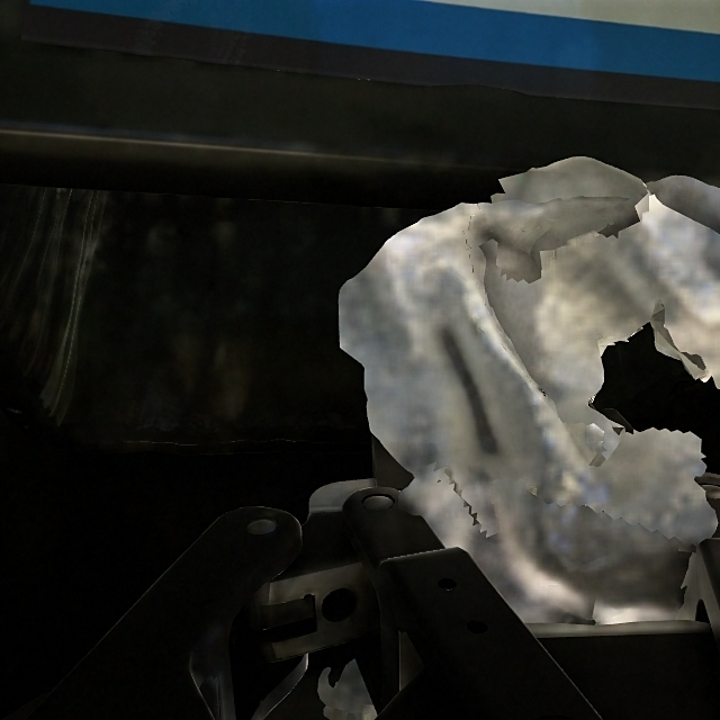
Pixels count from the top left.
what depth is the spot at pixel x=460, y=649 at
86 mm.
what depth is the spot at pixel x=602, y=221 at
143 mm.
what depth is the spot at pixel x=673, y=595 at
115 mm.
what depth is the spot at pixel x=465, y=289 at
132 mm.
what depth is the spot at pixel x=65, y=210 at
385 mm.
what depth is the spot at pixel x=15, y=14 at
137 mm.
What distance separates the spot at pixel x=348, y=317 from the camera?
152 mm.
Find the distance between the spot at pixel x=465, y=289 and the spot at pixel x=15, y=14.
92 mm.
